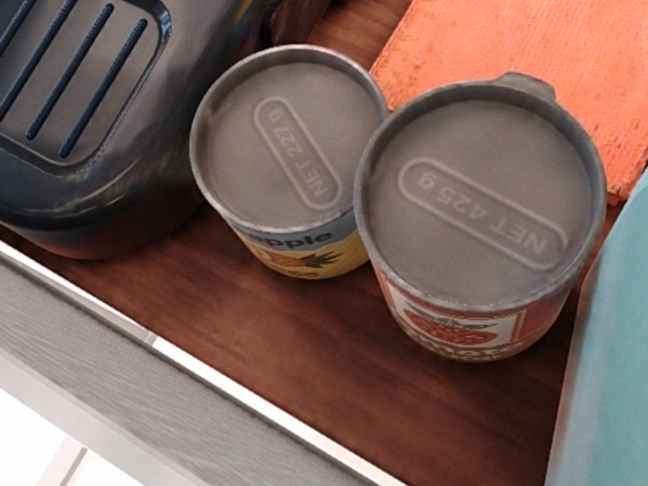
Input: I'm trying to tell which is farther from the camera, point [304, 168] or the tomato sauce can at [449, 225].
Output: Point [304, 168]
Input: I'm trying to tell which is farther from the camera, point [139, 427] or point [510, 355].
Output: Point [510, 355]
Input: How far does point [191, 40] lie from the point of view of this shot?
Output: 28.9 centimetres
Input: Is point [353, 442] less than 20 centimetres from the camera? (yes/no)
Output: No
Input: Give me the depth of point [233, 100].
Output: 27.5 centimetres
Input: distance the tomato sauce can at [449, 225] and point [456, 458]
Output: 9.4 centimetres
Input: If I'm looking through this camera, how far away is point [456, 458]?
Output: 27.7 centimetres
